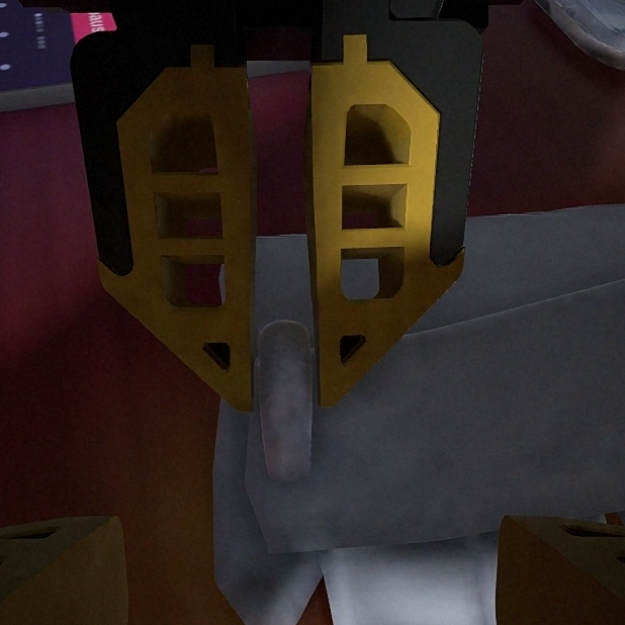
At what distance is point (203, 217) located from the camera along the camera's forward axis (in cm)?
16.6

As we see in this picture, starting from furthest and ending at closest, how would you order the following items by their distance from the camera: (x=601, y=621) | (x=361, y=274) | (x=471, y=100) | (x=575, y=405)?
(x=361, y=274) > (x=575, y=405) > (x=471, y=100) > (x=601, y=621)

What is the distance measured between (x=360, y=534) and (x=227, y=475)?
0.032 m

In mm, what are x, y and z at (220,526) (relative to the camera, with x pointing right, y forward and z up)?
(-18, 148, -41)

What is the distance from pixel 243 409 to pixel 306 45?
82mm

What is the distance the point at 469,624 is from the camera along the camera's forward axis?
0.453ft

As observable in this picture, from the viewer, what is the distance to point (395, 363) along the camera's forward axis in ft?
0.509

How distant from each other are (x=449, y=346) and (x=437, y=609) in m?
0.050

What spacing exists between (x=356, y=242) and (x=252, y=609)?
2.71 inches

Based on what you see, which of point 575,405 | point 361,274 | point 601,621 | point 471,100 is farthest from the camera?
point 361,274

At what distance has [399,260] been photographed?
0.135 meters

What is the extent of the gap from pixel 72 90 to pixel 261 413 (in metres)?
0.150

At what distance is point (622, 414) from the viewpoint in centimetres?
13.9

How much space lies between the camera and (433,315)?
0.174 metres

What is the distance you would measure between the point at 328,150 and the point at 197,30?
2.7 centimetres

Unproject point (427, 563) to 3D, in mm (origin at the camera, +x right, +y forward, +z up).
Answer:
(21, 143, -47)

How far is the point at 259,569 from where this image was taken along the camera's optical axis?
14.1 cm

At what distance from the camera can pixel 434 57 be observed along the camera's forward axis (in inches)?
4.64

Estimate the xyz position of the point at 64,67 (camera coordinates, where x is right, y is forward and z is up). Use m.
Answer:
(-0.081, 0.249, 0.080)

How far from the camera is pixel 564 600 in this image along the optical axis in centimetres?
6.2

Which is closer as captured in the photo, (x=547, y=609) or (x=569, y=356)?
(x=547, y=609)

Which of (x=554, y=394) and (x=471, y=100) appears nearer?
(x=471, y=100)

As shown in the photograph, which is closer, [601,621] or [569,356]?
[601,621]
